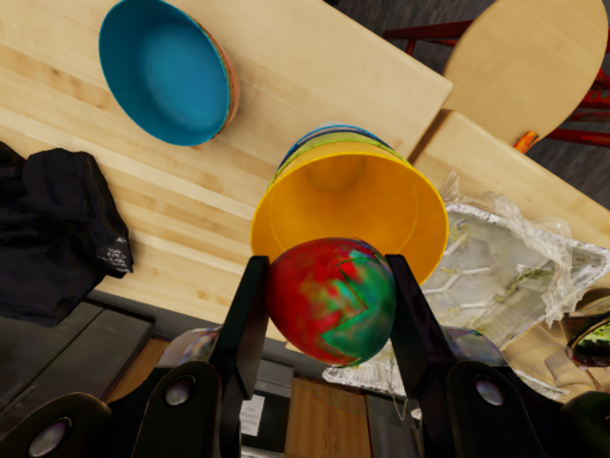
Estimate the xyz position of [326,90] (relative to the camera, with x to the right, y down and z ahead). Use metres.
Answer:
(0.028, -0.169, 0.270)

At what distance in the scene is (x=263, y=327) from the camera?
0.074 m

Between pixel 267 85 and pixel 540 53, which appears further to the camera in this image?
pixel 540 53

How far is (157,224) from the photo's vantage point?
1.304 feet

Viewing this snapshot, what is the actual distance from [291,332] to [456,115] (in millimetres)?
333

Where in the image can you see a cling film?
(546, 239)

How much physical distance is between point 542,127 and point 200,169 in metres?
0.709

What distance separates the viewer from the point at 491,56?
41.0 cm

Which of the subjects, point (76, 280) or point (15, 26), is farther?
point (76, 280)

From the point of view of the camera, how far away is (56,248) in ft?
1.106

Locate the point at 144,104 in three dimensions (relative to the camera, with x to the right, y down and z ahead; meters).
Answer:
(-0.176, -0.138, 0.259)

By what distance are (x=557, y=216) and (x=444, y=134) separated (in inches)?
9.66

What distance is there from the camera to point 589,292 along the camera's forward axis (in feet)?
1.280

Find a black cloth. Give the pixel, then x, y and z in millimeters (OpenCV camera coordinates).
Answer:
(48, 203), at (-348, -34, 327)

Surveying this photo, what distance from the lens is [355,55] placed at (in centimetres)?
24.9

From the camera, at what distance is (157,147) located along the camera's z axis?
0.326 metres

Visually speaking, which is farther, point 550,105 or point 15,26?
point 550,105

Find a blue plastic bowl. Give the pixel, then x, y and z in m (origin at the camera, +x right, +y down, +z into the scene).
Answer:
(170, 54), at (-0.143, -0.186, 0.249)

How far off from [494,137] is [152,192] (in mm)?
500

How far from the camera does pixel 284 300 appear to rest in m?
0.067
